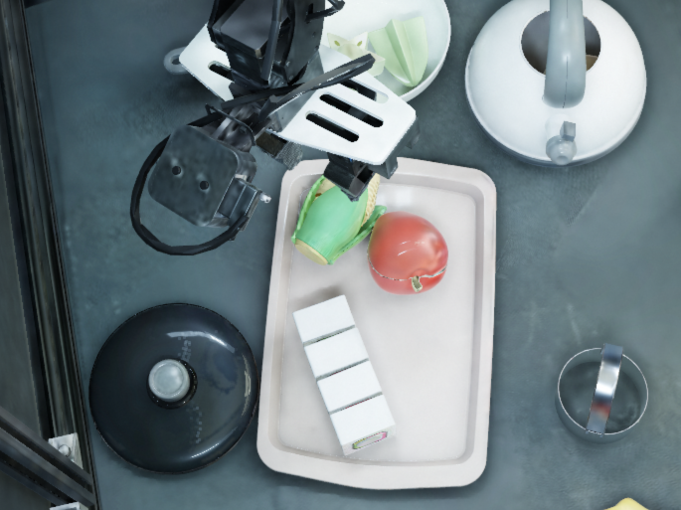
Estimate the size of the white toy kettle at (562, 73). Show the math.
True size ≈ 12.4 cm
Edges: (489, 139), (624, 19)
Size in the image = √((624 − 489)² + (139 − 19)²) = 181 px
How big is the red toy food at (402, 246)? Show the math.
True size ≈ 5.4 cm
Edges: (372, 232), (446, 267)
Size in the image = √((446 − 372)² + (267 − 232)²) = 82 px
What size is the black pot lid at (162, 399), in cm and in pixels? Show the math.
True size ≈ 11.4 cm
Edges: (112, 450), (235, 327)
Size in the image = √((235 − 112)² + (450 − 327)²) = 174 px
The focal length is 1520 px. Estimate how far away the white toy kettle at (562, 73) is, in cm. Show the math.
Depth = focal length × true size ÷ size in the image = 1520 × 12.4 ÷ 181 = 104.1 cm
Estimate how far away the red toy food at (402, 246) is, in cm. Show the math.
Depth = focal length × true size ÷ size in the image = 1520 × 5.4 ÷ 82 = 100.1 cm
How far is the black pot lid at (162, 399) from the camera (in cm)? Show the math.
Depth = focal length × true size ÷ size in the image = 1520 × 11.4 ÷ 174 = 99.6 cm
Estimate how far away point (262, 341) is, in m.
1.03
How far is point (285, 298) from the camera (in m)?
1.04
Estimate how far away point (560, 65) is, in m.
0.96
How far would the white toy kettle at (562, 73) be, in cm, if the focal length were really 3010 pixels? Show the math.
Depth = focal length × true size ÷ size in the image = 3010 × 12.4 ÷ 181 = 206.2 cm
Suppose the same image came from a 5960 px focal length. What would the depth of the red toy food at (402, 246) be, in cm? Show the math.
Depth = focal length × true size ÷ size in the image = 5960 × 5.4 ÷ 82 = 392.5 cm
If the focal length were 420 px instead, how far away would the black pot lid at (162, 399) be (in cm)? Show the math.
Depth = focal length × true size ÷ size in the image = 420 × 11.4 ÷ 174 = 27.5 cm
